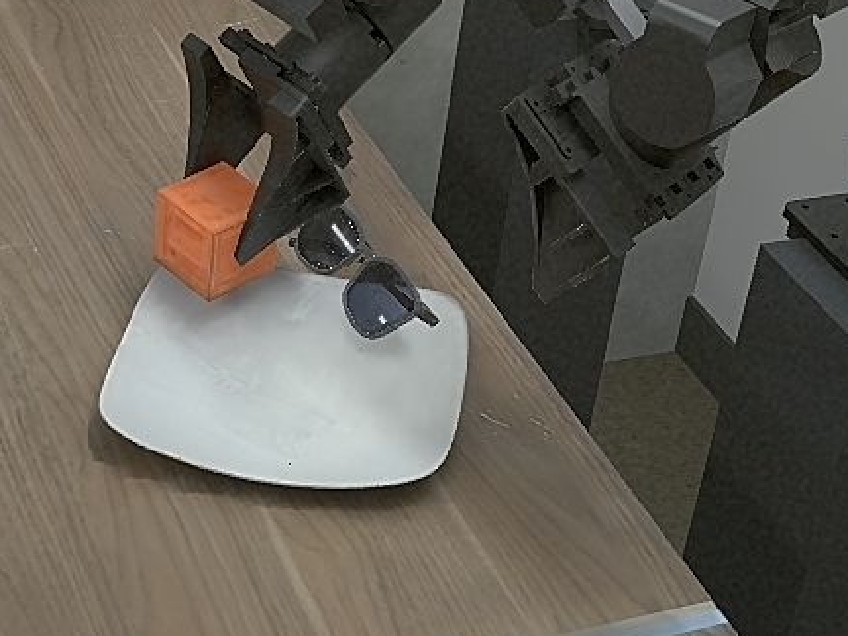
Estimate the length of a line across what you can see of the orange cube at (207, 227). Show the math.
Physical span ≈ 7.6 cm
Edge pixels: (185, 179), (235, 289)
Span in pixels = √((235 − 185)² + (289 − 179)²) = 121 px
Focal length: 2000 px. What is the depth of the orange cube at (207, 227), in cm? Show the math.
Depth = focal length × physical span / span in pixels = 2000 × 7.6 / 121 = 125.6 cm
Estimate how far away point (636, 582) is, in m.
1.117
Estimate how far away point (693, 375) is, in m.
2.815
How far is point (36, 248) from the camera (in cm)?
131.6
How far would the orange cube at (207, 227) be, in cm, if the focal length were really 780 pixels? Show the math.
Depth = focal length × physical span / span in pixels = 780 × 7.6 / 121 = 49.0 cm
